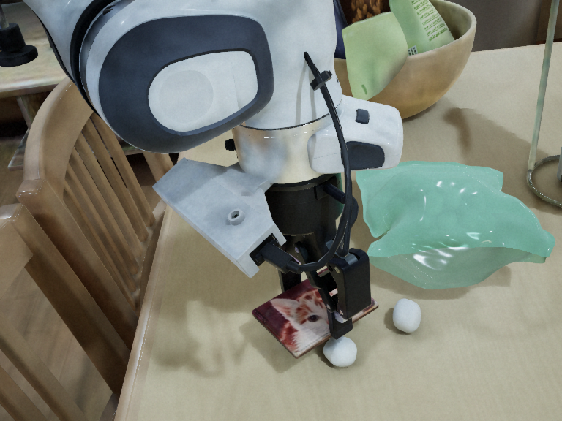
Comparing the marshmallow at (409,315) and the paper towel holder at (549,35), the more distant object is the paper towel holder.
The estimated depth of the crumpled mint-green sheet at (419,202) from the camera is 61.0 centimetres.
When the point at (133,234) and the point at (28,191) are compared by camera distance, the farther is the point at (133,234).
